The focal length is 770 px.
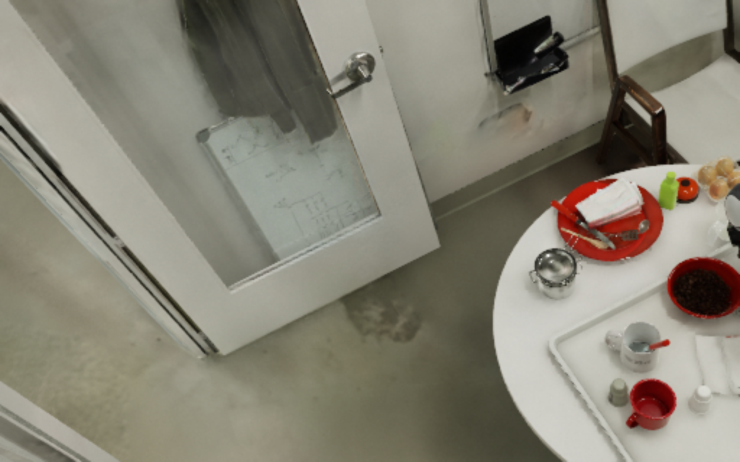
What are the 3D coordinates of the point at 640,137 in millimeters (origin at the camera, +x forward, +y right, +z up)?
(3019, 1070, 368)

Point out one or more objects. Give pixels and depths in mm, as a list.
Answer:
- red plate [655, 214]: 1934 mm
- red handled knife [575, 220]: 1967 mm
- white printed mug [642, 365]: 1692 mm
- red mug [654, 412]: 1665 mm
- white shaker [701, 403]: 1605 mm

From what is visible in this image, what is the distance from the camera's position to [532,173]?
3.044m

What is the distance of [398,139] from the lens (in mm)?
2426

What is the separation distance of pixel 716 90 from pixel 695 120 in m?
0.159

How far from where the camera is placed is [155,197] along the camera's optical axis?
2.199 m

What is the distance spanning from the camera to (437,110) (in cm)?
260.3

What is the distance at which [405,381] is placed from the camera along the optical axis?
266.0cm

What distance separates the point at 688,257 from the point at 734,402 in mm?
376

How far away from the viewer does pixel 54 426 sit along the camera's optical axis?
1267mm

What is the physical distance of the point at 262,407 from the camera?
8.969 ft

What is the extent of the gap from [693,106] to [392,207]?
107.0cm

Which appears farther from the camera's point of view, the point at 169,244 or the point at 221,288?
the point at 221,288

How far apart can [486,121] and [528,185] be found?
0.406m

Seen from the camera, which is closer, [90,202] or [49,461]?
[49,461]

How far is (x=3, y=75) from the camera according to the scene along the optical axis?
1761mm

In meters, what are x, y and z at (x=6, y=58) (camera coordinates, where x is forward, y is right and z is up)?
(1.735, -0.824, 0.392)

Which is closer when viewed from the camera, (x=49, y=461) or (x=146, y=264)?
(x=49, y=461)
